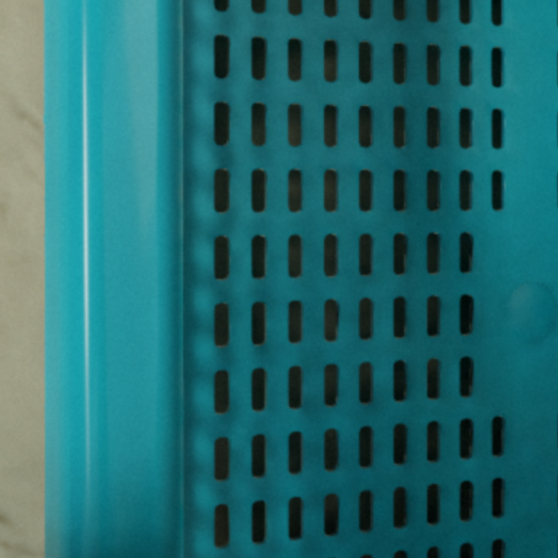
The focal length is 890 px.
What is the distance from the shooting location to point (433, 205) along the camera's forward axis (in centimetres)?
23.7

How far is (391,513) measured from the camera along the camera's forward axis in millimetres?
222

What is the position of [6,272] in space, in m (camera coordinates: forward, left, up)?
(0.202, 0.063, 0.001)

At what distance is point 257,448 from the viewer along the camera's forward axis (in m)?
0.231

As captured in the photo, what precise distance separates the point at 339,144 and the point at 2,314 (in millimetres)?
88

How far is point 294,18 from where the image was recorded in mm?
201

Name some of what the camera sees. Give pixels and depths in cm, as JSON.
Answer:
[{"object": "teal plastic basket", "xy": [111, 241], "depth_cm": 8.6}]

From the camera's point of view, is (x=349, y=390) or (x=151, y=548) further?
(x=349, y=390)

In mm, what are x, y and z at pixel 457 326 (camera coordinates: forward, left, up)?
(224, -43, -11)

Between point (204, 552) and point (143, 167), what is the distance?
139 mm

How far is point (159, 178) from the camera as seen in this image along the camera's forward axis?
8.8 cm

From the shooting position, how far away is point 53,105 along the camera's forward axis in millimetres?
87

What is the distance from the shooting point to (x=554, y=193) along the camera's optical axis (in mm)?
231

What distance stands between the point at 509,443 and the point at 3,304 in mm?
128

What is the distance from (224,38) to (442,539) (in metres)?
0.132

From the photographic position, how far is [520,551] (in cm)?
23.7
